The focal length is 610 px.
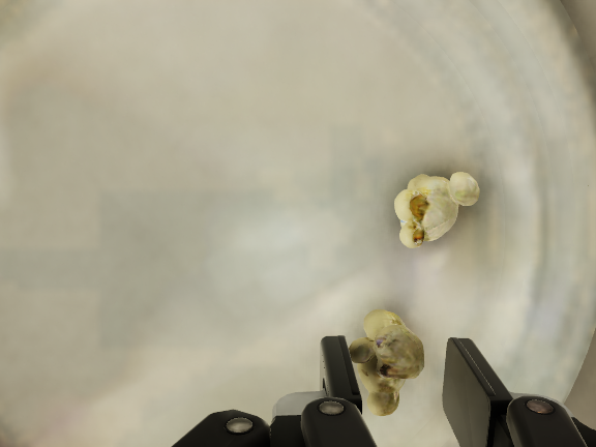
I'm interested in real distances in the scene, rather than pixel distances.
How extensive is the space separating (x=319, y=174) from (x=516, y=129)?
0.186 ft

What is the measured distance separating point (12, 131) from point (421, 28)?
0.113m

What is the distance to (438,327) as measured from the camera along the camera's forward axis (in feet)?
0.633

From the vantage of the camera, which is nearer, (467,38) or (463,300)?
(467,38)

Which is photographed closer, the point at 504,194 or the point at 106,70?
the point at 106,70

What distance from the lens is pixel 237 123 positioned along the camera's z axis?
16.9 cm

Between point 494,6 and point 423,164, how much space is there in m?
0.047

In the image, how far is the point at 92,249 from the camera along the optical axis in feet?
0.560

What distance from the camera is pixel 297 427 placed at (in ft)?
0.407

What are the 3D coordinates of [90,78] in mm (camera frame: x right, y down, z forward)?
(-54, -38, 161)

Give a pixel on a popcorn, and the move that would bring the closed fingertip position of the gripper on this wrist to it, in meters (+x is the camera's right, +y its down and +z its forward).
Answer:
[427,204], offset (0.010, -0.045, 0.002)

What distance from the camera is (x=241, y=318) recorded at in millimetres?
182

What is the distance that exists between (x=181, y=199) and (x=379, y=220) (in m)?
0.058

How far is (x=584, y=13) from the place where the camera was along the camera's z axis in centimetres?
17.9

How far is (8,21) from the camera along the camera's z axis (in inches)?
6.04

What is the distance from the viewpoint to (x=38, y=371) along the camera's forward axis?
0.176 metres

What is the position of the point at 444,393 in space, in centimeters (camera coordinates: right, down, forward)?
(4.0, 4.7, 16.8)
